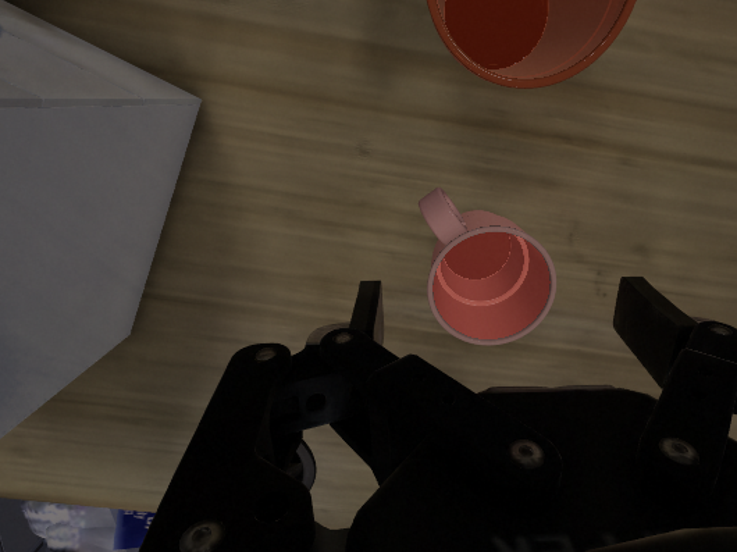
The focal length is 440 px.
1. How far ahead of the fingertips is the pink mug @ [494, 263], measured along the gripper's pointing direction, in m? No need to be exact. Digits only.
0.10
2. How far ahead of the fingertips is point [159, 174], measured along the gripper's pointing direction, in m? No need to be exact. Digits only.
0.08
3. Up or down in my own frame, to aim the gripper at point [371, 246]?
down
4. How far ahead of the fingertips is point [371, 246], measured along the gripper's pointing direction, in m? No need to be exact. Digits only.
0.10
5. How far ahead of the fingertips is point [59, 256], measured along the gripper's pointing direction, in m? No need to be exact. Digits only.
0.02
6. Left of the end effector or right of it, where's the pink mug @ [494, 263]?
right
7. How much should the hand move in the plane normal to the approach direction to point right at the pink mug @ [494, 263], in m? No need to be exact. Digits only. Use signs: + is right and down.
[0.02, 0.03]
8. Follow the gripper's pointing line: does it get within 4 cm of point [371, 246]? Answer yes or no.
No
